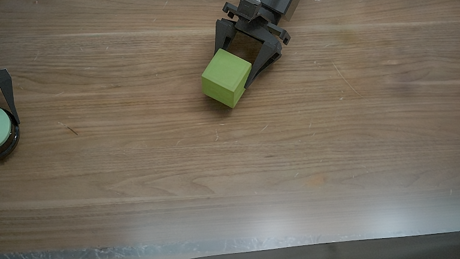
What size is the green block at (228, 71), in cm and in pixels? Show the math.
True size ≈ 7.4 cm
Edge pixels: (215, 98), (236, 56)
Size in pixels = sqrt((236 - 215)^2 + (98 - 56)^2) = 47 px
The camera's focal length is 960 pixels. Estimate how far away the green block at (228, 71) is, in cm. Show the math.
Distance = focal length * true size / size in pixels = 960 * 7.4 / 47 = 151.1 cm
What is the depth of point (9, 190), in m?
1.413
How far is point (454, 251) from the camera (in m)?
0.529
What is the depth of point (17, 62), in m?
1.507
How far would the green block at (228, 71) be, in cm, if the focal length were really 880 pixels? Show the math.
Distance = focal length * true size / size in pixels = 880 * 7.4 / 47 = 138.6 cm
